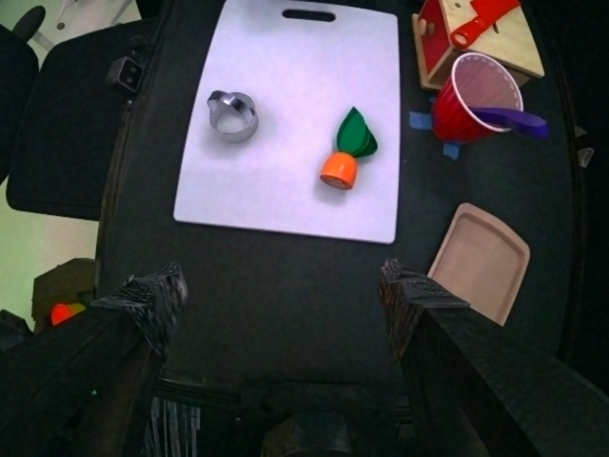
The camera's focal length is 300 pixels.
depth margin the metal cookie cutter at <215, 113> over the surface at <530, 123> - 12.5 cm
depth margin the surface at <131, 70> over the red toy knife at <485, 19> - 7.6 cm
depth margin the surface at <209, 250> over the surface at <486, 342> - 30.6 cm
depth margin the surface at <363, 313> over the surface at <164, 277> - 27.4 cm
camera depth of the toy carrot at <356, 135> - 33.0 cm
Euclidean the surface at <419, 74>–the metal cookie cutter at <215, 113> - 29.1 cm
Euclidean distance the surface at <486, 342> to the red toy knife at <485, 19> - 40.5 cm
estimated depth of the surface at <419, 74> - 37.1 cm
